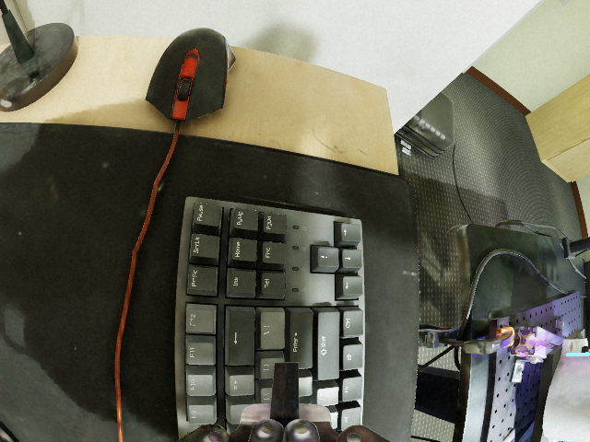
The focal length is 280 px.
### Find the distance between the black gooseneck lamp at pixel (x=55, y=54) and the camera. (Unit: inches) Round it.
7 inches

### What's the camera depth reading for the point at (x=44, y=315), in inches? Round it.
5 inches

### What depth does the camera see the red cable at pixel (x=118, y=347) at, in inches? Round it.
6 inches

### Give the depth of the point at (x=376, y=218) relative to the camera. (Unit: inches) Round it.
9 inches

